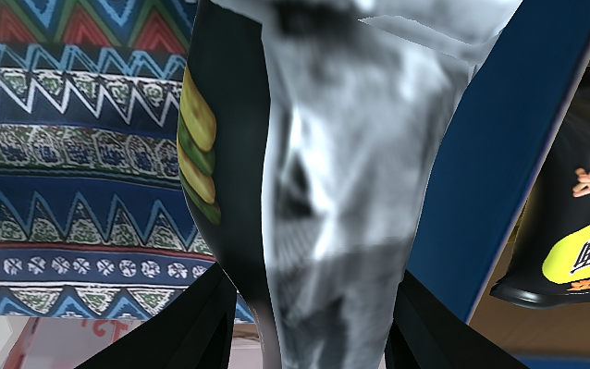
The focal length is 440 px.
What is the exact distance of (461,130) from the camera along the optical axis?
6.28 inches

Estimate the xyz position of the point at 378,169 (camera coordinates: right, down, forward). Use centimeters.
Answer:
(1.5, -0.3, 7.9)

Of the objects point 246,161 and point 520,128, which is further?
point 520,128

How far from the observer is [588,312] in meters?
0.223

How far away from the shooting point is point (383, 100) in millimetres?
75

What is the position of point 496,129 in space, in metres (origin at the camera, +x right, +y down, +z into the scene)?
(0.060, -0.017, 0.132)

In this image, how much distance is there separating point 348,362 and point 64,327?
70.4 cm

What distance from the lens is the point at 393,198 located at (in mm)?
83

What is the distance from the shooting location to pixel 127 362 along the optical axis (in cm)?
6.5

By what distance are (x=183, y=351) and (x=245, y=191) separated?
0.028m

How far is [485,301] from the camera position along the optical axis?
8.91 inches

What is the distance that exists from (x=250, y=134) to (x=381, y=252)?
0.037 metres

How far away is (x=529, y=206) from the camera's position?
18.0 centimetres

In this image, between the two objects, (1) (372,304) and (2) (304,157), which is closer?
(2) (304,157)

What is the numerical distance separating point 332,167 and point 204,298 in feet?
0.121

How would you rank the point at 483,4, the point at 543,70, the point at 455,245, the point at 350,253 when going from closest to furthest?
1. the point at 483,4
2. the point at 350,253
3. the point at 543,70
4. the point at 455,245

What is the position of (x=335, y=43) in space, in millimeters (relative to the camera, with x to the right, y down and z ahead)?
(6, -22, 70)

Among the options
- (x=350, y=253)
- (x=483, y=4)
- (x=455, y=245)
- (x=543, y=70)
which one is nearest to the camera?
(x=483, y=4)

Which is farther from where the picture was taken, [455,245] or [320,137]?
[455,245]

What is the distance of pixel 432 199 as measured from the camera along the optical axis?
187 mm

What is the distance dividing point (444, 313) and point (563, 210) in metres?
0.105

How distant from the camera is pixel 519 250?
0.186 metres

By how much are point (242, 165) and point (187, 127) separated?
0.040ft
